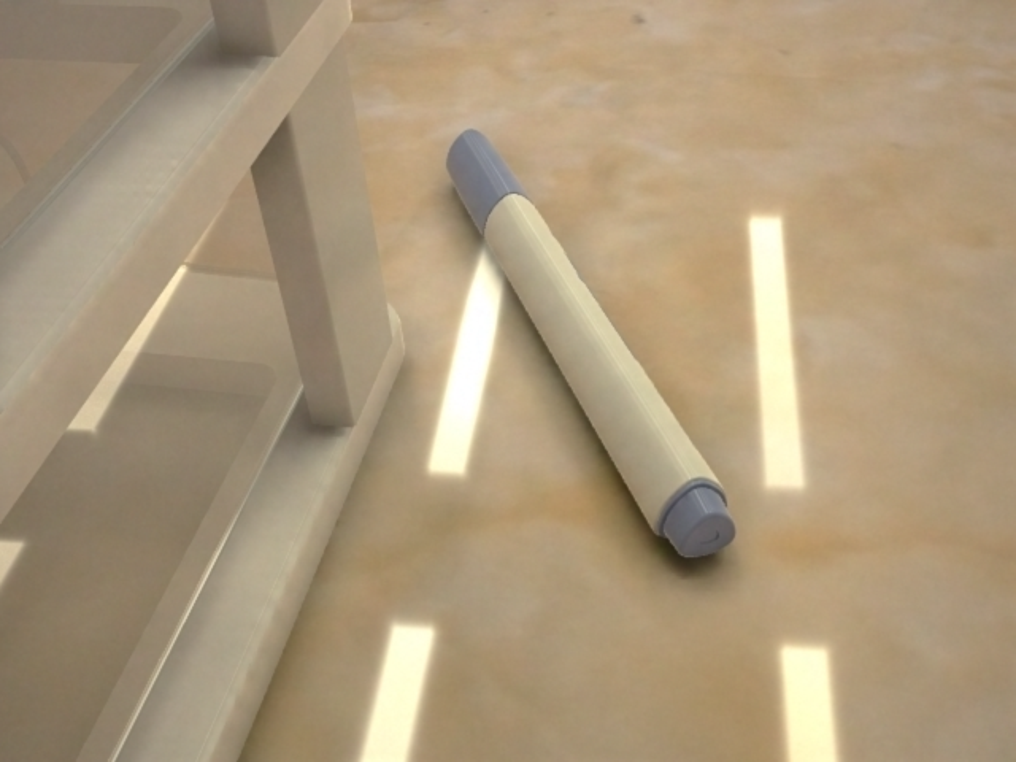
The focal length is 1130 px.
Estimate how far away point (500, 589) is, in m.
0.173
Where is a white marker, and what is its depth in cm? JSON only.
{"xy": [692, 513], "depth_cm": 16.8}
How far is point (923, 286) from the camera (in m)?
0.223
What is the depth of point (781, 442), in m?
0.193
